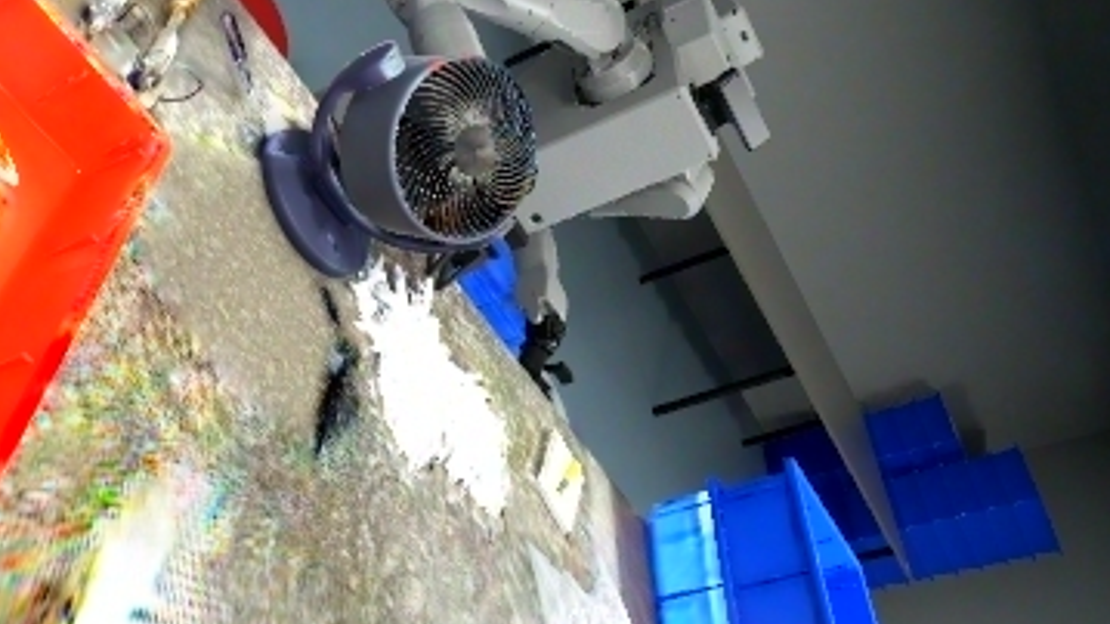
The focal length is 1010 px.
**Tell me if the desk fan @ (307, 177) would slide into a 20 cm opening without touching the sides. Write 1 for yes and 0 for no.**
0

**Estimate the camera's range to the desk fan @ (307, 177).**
In this image, the depth of the desk fan @ (307, 177) is roughly 119.0 cm.

